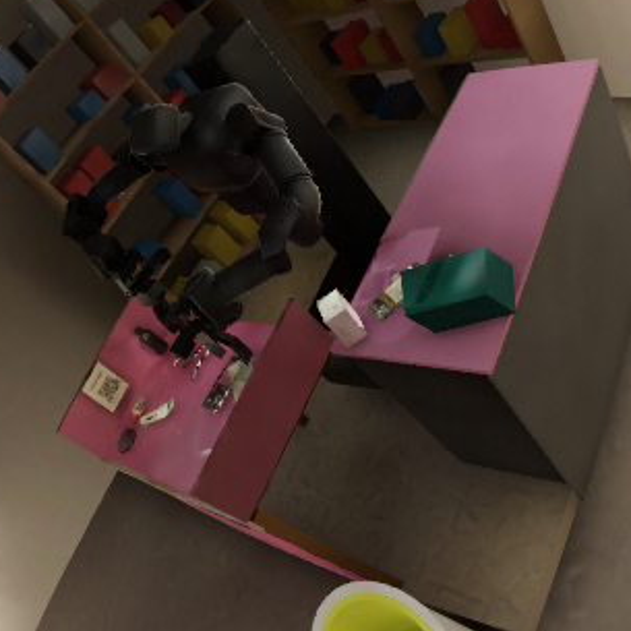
distance camera the point at 414,52
Reply in plain English.
It's roughly 2.82 m from the lens.
If I'm looking through this camera, how far away is the point at 530,464? Reply in plain English.
Around 1.72 m.
What's the 3D distance the point at 176,623 to the teal carton located at 478,292? Reply in plain English.
Approximately 2.00 m.
What is the depth value of the teal carton located at 478,292? Reply in plain English.
Somewhere near 1.27 m.
Which is closer to the camera if you compare the point at 176,623 and the point at 625,402? Reply in plain English.
The nearer one is the point at 625,402.
please estimate depth for the point at 34,50
Reply in plain English.
I'd estimate 2.43 m.
